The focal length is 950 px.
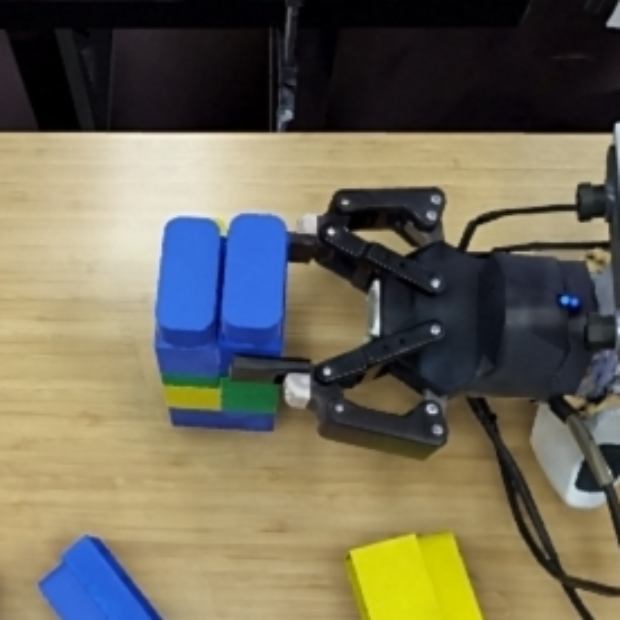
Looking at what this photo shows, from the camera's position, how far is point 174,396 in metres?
0.52

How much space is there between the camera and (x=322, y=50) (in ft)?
3.85

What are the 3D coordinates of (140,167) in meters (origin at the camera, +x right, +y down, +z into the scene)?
(-0.117, -0.097, 0.645)

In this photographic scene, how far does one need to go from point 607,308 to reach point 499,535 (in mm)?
169

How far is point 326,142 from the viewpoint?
26.09 inches

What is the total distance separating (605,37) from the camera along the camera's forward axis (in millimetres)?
1706

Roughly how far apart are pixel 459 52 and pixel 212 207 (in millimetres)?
1143

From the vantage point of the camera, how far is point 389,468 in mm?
574

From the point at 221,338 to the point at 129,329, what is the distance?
0.536ft

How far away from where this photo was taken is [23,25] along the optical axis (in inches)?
27.26

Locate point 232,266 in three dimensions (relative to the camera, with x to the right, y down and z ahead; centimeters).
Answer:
(-3.7, -2.0, 44.5)

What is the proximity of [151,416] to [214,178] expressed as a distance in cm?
17.3

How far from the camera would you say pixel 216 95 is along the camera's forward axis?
1611mm

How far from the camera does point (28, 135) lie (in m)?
0.65
